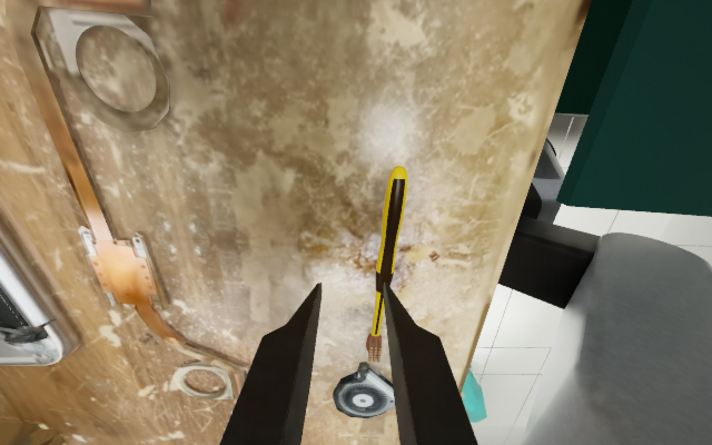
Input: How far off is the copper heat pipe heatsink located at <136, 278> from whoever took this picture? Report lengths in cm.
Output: approximately 16.0 centimetres
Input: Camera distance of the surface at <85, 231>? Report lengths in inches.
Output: approximately 5.8 inches
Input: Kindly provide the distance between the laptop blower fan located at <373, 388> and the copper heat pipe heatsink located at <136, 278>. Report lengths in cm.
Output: approximately 18.6 centimetres
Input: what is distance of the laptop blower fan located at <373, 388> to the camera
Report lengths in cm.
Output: approximately 20.5 centimetres
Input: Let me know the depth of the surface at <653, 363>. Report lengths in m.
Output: approximately 0.224 metres
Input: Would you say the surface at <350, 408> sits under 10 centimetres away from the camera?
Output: no
